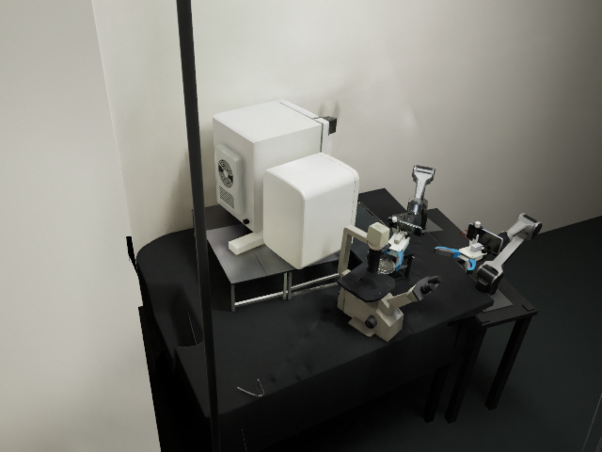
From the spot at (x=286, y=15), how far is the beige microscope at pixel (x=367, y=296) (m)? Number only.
1.25
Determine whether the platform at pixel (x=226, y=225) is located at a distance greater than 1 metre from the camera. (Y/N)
Y.
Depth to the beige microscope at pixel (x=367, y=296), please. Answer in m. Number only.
2.00
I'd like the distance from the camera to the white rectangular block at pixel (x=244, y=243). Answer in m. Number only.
2.23
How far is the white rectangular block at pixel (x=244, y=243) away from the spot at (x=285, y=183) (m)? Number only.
0.38
